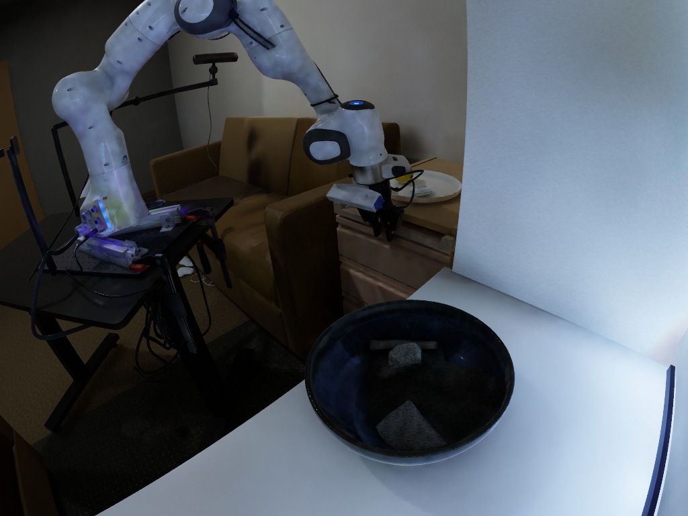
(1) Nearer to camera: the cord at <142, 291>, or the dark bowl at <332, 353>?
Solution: dark bowl
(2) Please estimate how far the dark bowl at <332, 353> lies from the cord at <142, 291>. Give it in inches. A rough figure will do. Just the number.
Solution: 18
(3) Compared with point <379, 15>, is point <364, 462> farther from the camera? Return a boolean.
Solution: False
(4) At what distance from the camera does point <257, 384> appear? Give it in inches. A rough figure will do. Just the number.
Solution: 50
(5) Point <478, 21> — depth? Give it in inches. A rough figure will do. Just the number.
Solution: 12
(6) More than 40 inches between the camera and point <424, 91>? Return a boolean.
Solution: True
